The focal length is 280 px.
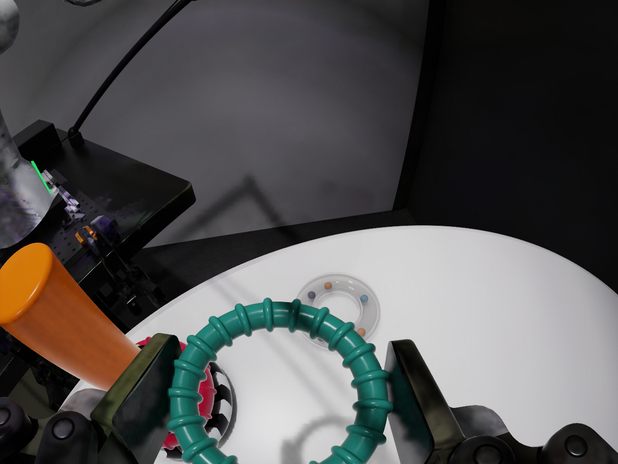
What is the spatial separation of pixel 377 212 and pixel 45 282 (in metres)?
2.025

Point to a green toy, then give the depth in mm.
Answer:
(362, 356), 72 mm

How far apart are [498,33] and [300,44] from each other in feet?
2.984

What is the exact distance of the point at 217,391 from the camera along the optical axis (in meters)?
0.192

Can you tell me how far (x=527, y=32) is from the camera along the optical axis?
649 millimetres

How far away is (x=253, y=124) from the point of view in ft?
4.476

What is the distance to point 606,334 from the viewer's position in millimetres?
209

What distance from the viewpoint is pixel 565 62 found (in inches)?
21.54

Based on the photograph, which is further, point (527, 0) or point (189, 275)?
point (189, 275)

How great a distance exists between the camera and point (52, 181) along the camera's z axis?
43.8 cm

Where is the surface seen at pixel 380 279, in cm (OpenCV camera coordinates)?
(7.9, 5.2, 29.9)

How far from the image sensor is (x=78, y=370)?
3.43 inches

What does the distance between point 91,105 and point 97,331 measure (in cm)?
85.0

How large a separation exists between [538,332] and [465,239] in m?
0.158

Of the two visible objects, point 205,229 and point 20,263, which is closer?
point 20,263

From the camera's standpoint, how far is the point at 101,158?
57.7 centimetres

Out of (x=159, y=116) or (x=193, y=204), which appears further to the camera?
(x=193, y=204)

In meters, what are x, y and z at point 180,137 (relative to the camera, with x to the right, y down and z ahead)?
(-0.672, -0.495, 1.308)

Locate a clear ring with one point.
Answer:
(316, 290)
